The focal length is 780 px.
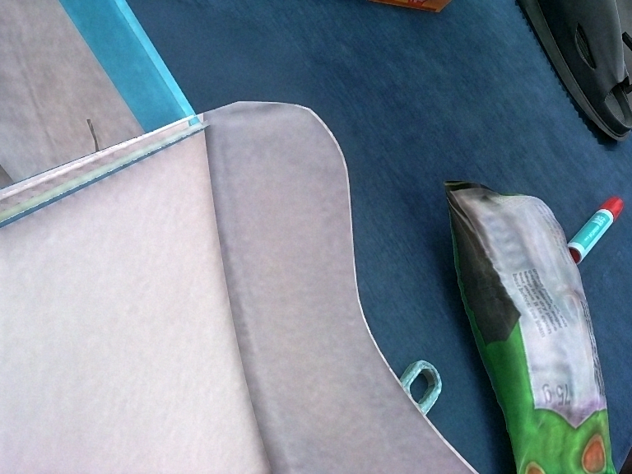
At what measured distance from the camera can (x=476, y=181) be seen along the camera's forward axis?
1.774ft

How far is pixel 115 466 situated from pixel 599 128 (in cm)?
68.3

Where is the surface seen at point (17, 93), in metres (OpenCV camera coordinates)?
(-0.098, -0.047, 0.256)

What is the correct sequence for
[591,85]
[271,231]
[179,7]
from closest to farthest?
[271,231]
[179,7]
[591,85]

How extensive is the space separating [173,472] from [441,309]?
0.25 metres

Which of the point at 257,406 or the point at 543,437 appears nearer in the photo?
the point at 257,406

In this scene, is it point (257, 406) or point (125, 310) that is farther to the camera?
point (257, 406)

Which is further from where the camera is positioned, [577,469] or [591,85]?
[591,85]

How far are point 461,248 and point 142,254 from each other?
271 mm

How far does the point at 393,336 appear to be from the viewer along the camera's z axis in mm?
402

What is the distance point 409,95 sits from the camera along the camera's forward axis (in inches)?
20.84

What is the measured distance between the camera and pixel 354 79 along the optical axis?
1.604ft

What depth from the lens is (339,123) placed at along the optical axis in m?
0.46

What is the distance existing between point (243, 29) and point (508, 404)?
250 millimetres

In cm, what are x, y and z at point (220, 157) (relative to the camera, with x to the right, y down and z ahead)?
(-2.8, -2.3, 22.4)

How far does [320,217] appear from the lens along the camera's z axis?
0.22m

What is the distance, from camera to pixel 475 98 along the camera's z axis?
23.67 inches

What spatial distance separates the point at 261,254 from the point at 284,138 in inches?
1.47

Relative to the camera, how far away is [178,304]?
0.22 m

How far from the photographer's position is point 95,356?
0.19 meters

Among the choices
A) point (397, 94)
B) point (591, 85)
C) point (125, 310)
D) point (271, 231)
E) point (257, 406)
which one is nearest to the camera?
point (125, 310)

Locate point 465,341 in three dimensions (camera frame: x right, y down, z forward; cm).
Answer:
(8.5, 5.9, 44.5)

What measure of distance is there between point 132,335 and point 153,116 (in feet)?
0.21
